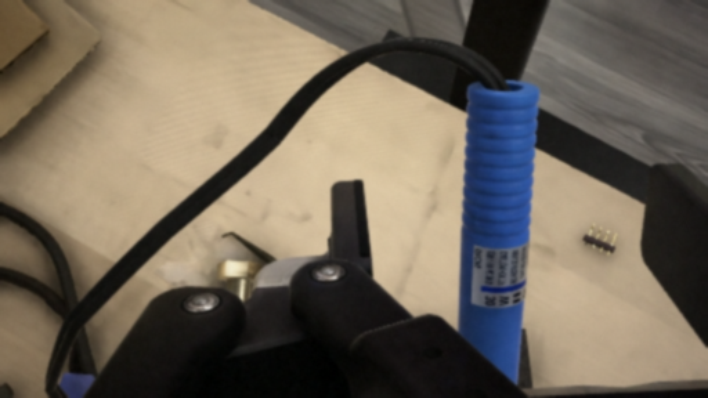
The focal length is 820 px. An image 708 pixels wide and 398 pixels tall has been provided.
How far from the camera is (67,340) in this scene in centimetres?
21.7

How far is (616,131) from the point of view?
1369 millimetres

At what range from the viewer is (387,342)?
97 mm

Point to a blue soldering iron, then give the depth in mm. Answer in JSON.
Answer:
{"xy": [484, 201], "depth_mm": 193}

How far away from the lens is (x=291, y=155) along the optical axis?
36.7cm

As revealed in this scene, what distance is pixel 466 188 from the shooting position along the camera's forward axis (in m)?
0.198

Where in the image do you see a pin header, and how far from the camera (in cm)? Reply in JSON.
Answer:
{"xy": [587, 238], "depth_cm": 35.3}

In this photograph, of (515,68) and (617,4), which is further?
(617,4)

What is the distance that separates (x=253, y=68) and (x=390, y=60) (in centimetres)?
94.8

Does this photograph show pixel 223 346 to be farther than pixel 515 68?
No

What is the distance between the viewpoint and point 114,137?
370 millimetres

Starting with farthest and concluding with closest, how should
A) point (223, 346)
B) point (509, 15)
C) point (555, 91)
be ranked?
point (555, 91), point (509, 15), point (223, 346)

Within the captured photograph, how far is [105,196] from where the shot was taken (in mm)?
362

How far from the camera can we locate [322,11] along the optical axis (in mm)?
1435

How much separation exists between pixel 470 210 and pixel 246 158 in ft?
0.188

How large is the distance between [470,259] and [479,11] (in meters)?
0.844

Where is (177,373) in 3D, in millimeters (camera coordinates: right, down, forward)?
(-21, 21, 100)

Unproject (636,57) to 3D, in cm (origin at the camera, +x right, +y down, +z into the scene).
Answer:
(48.5, -24.3, 140.9)

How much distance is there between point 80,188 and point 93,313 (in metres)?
0.164
